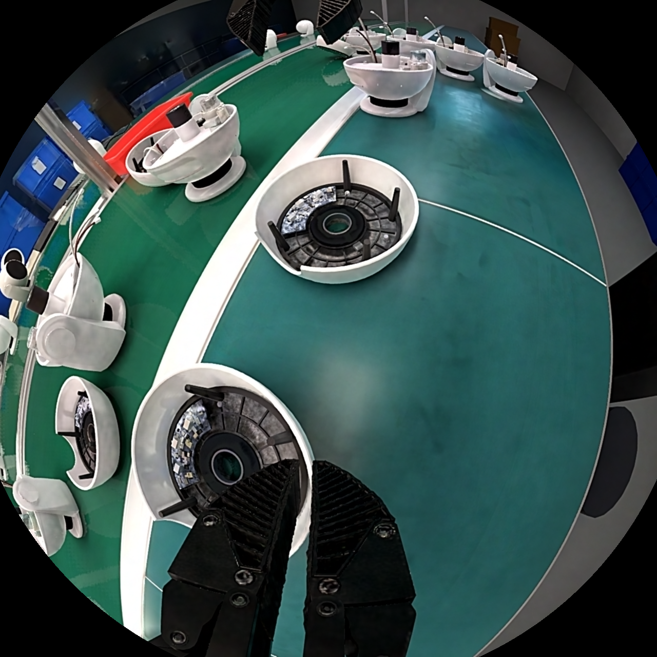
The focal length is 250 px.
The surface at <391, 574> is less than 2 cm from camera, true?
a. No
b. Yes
a. No

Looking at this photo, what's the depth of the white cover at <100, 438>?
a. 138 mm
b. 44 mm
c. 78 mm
a. 138 mm

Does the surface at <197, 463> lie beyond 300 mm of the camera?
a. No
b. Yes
a. No

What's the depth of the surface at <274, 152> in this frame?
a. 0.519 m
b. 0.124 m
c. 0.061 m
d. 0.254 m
d. 0.254 m

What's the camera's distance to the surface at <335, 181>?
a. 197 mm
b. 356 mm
a. 197 mm

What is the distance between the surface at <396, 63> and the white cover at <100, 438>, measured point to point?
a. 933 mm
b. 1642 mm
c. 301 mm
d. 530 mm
d. 530 mm

